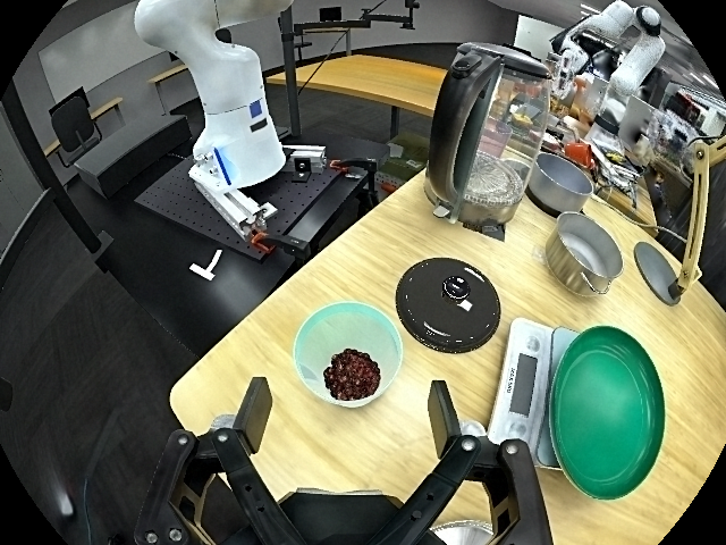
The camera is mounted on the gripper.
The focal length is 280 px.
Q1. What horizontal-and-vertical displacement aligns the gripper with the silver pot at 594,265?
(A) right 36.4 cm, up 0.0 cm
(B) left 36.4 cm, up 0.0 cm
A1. (A) right 36.4 cm, up 0.0 cm

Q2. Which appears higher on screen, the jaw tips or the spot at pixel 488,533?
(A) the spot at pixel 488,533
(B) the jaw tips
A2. (B) the jaw tips

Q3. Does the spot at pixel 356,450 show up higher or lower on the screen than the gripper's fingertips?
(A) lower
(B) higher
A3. (A) lower

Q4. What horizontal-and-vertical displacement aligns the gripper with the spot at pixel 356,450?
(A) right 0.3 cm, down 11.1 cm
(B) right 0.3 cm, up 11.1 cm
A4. (A) right 0.3 cm, down 11.1 cm

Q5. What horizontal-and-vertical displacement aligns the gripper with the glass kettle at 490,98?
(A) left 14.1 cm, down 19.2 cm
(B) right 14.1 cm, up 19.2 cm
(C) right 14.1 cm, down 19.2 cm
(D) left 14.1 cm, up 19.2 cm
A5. (B) right 14.1 cm, up 19.2 cm

